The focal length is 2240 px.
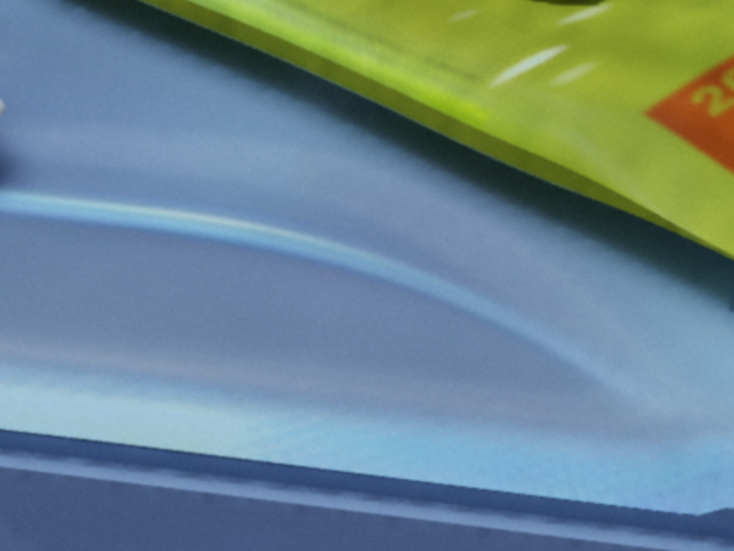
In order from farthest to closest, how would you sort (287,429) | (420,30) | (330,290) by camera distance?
1. (420,30)
2. (330,290)
3. (287,429)

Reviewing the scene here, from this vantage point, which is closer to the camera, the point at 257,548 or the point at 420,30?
the point at 257,548

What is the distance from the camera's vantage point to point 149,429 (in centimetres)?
40.1

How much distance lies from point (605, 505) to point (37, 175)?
14.7 cm

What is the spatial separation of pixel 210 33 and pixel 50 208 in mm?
76

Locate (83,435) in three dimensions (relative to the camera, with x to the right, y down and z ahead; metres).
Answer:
(-0.051, 0.029, 0.403)

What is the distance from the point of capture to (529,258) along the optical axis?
0.43m

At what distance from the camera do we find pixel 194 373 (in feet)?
1.33

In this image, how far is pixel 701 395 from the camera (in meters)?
0.39

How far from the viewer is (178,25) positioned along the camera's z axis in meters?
0.51

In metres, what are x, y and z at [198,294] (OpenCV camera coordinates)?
(-0.032, 0.004, 0.425)

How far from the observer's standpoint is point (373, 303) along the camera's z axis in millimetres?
421

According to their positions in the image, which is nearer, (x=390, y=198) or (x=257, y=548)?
(x=257, y=548)

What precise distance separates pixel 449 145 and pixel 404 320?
2.39 inches

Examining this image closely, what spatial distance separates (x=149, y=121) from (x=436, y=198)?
68 mm

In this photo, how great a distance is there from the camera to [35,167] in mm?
466

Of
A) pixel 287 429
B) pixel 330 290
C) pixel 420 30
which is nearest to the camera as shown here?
pixel 287 429

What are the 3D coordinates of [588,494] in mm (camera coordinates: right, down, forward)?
(38, 38, 384)

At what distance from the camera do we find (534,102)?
44.0 centimetres

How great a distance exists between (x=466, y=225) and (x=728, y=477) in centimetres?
8.5

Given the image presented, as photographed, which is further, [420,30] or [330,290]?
[420,30]

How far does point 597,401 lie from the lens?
0.39 metres

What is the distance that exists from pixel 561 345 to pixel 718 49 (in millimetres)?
82
